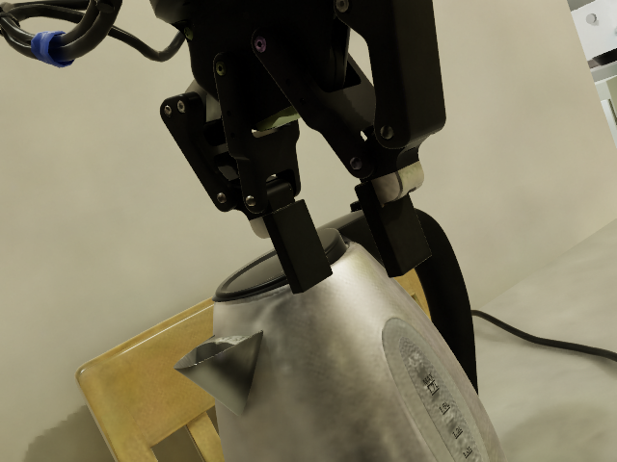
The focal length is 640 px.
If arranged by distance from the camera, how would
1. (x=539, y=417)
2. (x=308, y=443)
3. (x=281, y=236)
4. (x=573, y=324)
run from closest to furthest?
(x=281, y=236) → (x=308, y=443) → (x=539, y=417) → (x=573, y=324)

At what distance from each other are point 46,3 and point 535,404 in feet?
1.430

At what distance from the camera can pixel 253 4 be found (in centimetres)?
24.0

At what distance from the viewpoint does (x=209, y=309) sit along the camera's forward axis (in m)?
0.689

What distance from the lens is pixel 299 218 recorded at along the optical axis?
28.2 cm

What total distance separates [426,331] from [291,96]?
16.6cm

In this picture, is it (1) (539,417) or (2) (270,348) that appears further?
(1) (539,417)

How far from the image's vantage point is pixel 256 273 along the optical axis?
354 millimetres

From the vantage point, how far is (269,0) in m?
0.234

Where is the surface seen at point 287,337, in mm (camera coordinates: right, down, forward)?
(-10, 53, 316)

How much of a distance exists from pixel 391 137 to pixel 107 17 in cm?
10.4

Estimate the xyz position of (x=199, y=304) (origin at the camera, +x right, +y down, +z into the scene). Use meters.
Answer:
(-0.119, 0.080, 0.691)

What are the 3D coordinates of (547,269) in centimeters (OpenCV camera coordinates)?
(30.3, 5.0, 80.9)

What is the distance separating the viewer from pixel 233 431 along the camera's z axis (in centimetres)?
33.3

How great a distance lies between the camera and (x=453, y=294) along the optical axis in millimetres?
450

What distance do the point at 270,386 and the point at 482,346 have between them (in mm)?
392

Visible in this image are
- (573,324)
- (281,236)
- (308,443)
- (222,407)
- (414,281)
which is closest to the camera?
(281,236)

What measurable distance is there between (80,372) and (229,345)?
33.0 centimetres

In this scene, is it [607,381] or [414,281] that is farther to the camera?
[414,281]

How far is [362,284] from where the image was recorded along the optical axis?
1.089 ft

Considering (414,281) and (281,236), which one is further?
(414,281)

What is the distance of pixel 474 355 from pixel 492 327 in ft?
0.837

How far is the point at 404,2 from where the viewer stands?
20.6 centimetres
